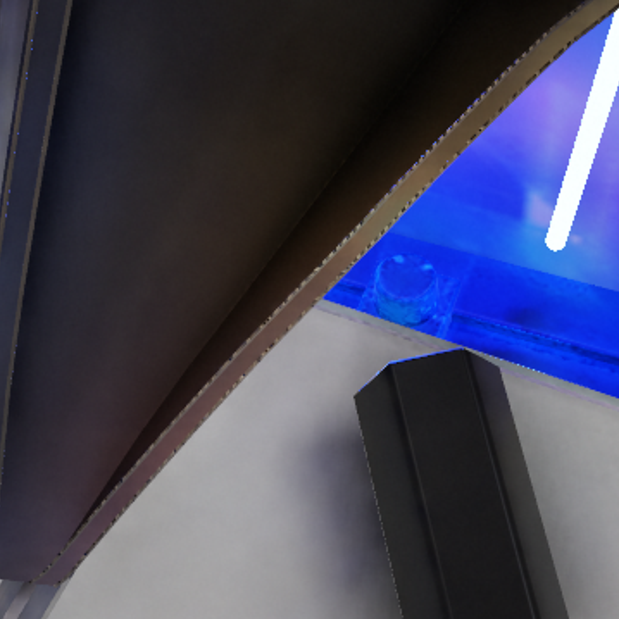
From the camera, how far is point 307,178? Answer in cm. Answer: 11.3 centimeters
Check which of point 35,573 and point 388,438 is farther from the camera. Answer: point 388,438
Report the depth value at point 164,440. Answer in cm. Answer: 11.2 centimeters
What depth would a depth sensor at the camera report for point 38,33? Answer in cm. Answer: 8.8 centimeters
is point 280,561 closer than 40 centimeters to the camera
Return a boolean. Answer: true
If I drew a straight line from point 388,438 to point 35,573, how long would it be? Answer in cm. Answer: 6.1 centimeters
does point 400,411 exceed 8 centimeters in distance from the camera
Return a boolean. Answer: true
